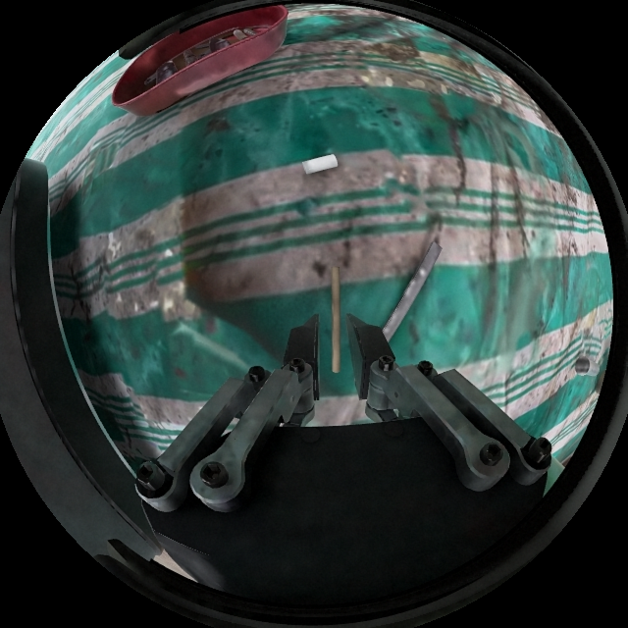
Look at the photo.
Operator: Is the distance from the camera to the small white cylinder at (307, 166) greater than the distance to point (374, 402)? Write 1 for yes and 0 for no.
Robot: 1
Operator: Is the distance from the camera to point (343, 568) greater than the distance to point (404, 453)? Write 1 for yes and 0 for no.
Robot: 0
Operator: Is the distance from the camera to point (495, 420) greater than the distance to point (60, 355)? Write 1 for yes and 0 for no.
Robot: 0
